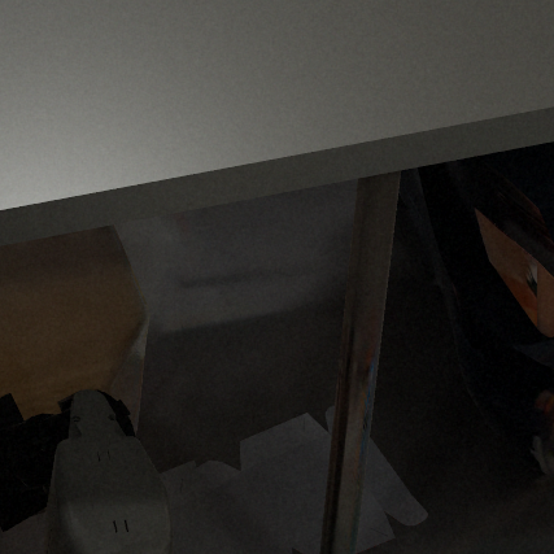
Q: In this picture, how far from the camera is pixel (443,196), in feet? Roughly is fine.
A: About 9 feet
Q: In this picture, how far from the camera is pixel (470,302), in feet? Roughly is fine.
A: About 9 feet
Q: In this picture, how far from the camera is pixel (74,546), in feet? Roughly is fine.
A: About 7 feet
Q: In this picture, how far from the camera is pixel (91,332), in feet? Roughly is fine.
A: About 9 feet
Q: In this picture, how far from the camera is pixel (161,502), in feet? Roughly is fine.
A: About 7 feet
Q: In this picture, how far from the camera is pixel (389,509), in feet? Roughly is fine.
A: About 9 feet
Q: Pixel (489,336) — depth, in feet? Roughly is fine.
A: About 9 feet
